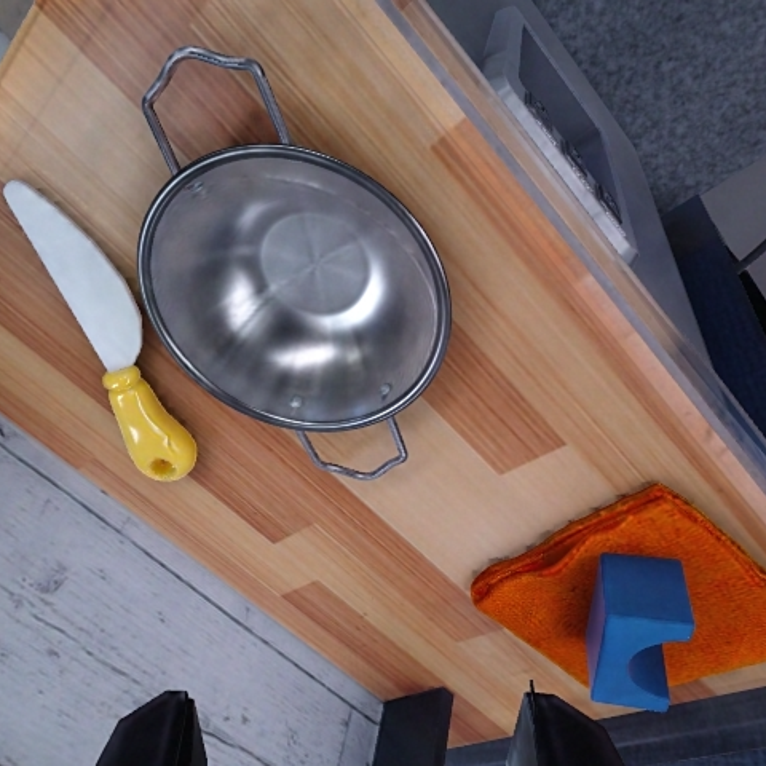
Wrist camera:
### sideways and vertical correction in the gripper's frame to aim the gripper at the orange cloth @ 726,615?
The sideways and vertical offset from the gripper's axis to the orange cloth @ 726,615 is 14.8 cm right and 11.1 cm down.

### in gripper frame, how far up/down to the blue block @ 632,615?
The TCP, moving up or down in the gripper's frame to center on the blue block @ 632,615, needs to go 8.5 cm down.

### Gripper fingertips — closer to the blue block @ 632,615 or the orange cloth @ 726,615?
Of the blue block @ 632,615 and the orange cloth @ 726,615, the one the claw is nearest to is the blue block.

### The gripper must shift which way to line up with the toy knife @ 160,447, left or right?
To center on the toy knife @ 160,447, the arm must translate left.

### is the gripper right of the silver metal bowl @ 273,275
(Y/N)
Y

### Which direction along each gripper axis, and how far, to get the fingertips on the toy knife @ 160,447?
The fingertips will meet the toy knife @ 160,447 after a gripper-frame move of 8.1 cm left, 5.5 cm down and 14.9 cm forward.

